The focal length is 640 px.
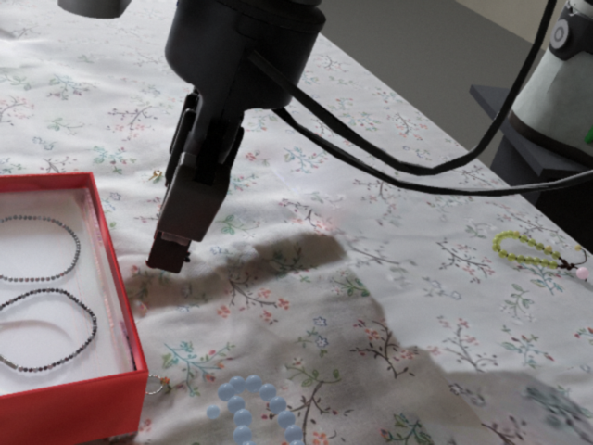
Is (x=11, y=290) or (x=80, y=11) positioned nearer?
(x=80, y=11)

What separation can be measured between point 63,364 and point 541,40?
0.967 ft

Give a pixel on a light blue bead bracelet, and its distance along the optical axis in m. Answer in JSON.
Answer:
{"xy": [229, 388], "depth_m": 0.397}

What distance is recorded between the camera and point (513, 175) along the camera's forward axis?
2.923 feet

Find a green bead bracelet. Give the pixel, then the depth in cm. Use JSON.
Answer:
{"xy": [498, 238], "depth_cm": 58.2}

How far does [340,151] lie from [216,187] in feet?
0.33

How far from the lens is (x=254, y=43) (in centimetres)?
31.1

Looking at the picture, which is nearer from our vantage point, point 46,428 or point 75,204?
point 46,428

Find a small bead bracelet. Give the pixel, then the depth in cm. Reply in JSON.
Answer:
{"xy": [78, 250], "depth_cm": 42.4}

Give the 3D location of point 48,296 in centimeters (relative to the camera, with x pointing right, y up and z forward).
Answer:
(-15.3, -4.6, 39.4)

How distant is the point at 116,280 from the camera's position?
395 millimetres

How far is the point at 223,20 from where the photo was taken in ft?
1.01

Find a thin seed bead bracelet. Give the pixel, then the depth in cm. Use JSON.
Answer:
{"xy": [61, 361], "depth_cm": 35.8}

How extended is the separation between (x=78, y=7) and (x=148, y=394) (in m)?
0.23

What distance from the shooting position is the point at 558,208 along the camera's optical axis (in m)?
0.85

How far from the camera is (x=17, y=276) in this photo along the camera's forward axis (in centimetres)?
39.9

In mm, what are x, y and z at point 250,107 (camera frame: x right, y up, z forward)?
(-24, 60, 331)

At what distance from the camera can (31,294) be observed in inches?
15.34

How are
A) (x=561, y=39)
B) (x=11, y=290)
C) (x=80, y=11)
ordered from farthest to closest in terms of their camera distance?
1. (x=561, y=39)
2. (x=11, y=290)
3. (x=80, y=11)

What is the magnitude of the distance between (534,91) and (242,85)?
1.892 ft

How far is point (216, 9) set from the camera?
0.31 m
